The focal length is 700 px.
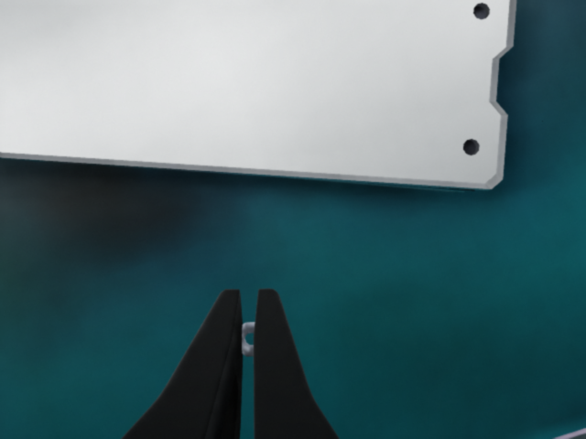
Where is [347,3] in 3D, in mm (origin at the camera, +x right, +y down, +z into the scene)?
(13, -51, 165)

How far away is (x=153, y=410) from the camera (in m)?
0.09

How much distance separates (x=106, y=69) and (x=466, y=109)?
8.5cm

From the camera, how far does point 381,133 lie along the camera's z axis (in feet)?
0.55

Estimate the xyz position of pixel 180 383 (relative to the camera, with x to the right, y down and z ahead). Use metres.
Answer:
(-0.015, 0.023, 0.097)

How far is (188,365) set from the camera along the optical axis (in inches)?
3.99

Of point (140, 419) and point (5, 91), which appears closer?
point (140, 419)

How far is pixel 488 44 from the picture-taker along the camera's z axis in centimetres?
16.6

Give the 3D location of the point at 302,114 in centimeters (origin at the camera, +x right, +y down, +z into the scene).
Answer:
(0.2, -2.5, 16.6)

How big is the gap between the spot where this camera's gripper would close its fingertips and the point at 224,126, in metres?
0.05

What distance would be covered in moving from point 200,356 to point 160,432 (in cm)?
1.8

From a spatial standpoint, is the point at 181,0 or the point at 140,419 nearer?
the point at 140,419

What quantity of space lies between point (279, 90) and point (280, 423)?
96 millimetres

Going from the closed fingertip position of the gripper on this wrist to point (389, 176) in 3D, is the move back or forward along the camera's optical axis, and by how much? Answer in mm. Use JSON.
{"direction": "forward", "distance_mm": 37}

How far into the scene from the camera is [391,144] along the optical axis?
16.7 centimetres

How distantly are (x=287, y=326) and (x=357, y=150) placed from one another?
66mm

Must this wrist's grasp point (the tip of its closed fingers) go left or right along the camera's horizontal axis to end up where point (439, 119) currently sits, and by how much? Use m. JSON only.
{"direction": "right", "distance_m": 0.043}

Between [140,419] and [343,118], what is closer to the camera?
[140,419]

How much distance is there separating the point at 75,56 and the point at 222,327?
0.284ft

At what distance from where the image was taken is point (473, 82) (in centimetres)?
16.6

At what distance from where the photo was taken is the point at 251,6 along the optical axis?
16.5 centimetres

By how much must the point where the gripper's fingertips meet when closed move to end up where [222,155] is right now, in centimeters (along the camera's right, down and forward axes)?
(-0.9, -3.2, 3.6)

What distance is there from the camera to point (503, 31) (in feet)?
0.54

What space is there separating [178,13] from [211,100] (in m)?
0.02

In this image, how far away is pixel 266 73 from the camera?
166 mm
